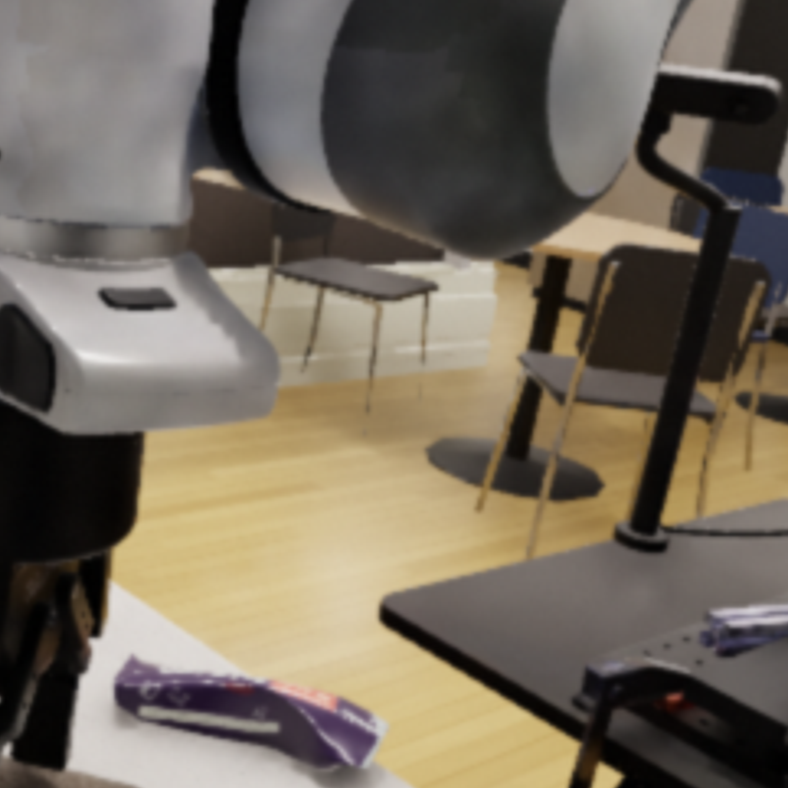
Is the width of the purple snack bar near 174,701 above 70 mm?
Nope
What depth would a depth sensor at the camera report for the purple snack bar near 174,701?
684 mm
How long do you think the purple snack bar near 174,701 is?
139 mm
